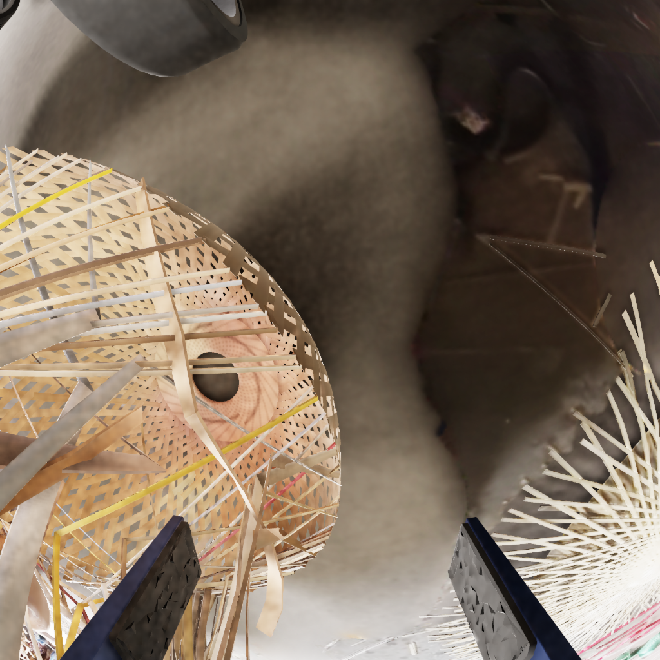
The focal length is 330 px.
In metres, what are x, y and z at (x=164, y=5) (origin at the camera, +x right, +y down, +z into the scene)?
(-0.060, -0.118, 0.066)

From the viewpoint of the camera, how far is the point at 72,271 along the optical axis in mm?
64

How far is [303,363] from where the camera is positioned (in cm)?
9.9

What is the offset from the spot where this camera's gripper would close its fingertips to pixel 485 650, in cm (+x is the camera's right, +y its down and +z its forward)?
(4.3, 1.2, -3.7)

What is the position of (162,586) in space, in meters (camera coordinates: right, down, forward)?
(-0.045, 0.069, 0.061)

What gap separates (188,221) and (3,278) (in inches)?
4.31

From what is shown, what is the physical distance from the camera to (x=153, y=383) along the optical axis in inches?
9.00

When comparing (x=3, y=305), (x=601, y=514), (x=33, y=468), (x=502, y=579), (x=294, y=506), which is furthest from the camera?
(x=601, y=514)

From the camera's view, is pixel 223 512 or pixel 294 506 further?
pixel 223 512

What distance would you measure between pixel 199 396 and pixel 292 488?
98 millimetres

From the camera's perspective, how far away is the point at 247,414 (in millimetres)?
229

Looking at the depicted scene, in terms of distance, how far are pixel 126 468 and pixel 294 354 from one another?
5.6 centimetres

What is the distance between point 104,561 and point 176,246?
0.214 metres

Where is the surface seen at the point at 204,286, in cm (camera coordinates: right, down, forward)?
(-3.3, -1.1, 8.1)

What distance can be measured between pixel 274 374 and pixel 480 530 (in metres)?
0.161

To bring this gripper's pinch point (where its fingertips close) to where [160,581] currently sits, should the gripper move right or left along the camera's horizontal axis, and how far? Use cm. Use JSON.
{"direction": "left", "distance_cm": 4.3}

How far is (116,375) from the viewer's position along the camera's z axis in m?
0.062

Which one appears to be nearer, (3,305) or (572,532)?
(3,305)

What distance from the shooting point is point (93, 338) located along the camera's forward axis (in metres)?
0.191

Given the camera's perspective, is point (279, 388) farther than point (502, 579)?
Yes

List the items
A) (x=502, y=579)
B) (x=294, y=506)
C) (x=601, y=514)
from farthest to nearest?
(x=601, y=514) → (x=294, y=506) → (x=502, y=579)

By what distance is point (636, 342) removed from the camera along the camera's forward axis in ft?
0.597

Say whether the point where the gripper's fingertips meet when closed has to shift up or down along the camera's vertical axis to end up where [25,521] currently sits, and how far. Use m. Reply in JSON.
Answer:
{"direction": "up", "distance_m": 0.041}

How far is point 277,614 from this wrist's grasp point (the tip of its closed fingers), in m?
0.037

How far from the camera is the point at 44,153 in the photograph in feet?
0.209

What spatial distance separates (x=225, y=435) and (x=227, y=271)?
0.186 m

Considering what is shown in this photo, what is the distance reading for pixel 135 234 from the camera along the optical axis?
15.5cm
